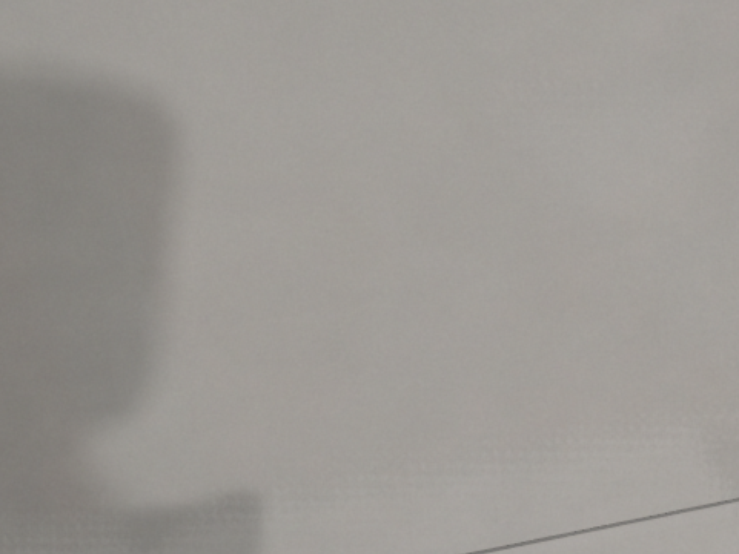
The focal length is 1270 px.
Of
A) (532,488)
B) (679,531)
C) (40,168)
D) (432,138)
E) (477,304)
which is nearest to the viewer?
(40,168)

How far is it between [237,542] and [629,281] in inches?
3.10

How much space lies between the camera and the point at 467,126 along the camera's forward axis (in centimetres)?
17.8

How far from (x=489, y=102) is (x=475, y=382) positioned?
5.5cm

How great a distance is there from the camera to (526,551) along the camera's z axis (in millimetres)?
249

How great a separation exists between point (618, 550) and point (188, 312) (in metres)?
0.126

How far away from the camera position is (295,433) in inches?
7.94

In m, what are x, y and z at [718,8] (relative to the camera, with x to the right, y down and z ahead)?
(0.050, -0.038, 0.183)

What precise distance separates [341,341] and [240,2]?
0.196 feet

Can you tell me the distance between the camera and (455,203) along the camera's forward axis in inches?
7.30

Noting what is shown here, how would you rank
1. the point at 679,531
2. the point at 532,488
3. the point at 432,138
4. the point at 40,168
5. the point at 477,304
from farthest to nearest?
the point at 679,531 > the point at 532,488 > the point at 477,304 > the point at 432,138 > the point at 40,168

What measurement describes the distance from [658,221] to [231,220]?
0.074 m

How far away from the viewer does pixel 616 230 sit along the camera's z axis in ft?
0.665

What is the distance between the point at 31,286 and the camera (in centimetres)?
16.5

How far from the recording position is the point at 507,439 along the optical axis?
8.85 inches

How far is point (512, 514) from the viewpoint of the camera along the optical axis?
0.786 feet

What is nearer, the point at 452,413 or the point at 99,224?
the point at 99,224

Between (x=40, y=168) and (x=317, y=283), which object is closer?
(x=40, y=168)

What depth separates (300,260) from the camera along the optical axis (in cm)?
18.0

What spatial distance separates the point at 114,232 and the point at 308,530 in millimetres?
76

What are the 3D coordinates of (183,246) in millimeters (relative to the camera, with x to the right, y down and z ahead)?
(-25, -4, 171)

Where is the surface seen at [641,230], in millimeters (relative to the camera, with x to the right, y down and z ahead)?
(44, -7, 205)

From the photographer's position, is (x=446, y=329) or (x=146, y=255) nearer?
(x=146, y=255)
